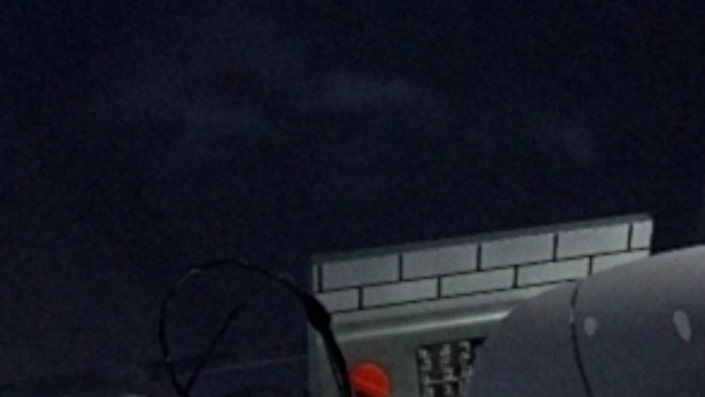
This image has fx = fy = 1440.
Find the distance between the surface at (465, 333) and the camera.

1.41 meters from the camera.

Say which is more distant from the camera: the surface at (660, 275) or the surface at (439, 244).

The surface at (439, 244) is the more distant one.

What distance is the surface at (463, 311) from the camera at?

Its depth is about 1.42 meters.

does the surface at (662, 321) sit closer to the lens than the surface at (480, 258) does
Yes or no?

Yes.

